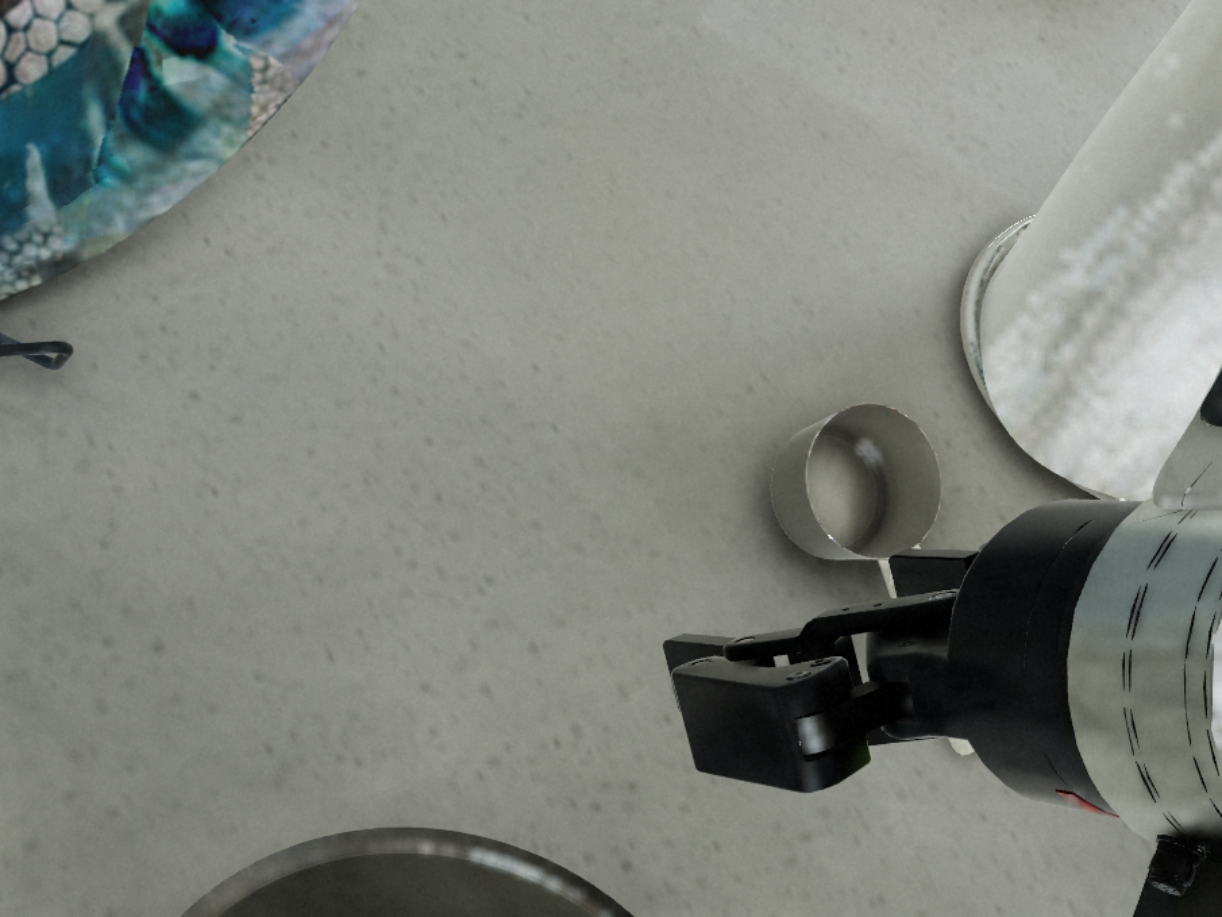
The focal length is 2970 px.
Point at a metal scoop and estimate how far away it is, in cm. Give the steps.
Position in the image: (863, 458)
Endpoints: (784, 444), (932, 524)
Apparent span = √((932 - 784)² + (524 - 444)²) = 168 px
True span ≈ 5.7 cm
Depth = focal length · true span / apparent span = 2970 · 5.7 / 168 = 100.8 cm
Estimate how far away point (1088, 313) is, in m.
1.022
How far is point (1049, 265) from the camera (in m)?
1.039
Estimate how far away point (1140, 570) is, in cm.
64.4
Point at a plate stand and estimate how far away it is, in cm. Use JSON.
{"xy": [14, 347], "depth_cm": 93.3}
